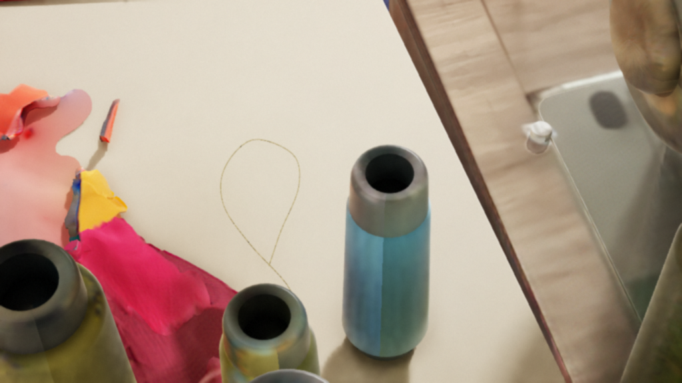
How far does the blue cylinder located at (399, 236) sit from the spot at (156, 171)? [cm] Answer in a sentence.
The actual distance between the spot at (156, 171) and the blue cylinder located at (399, 236) is close to 21.4 cm.
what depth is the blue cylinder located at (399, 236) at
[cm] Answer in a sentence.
The distance from the camera to the blue cylinder located at (399, 236) is 64.8 cm.
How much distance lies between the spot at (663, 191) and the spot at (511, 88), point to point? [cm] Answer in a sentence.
The straight-line distance between the spot at (663, 191) and the spot at (511, 88) is 11.6 cm.
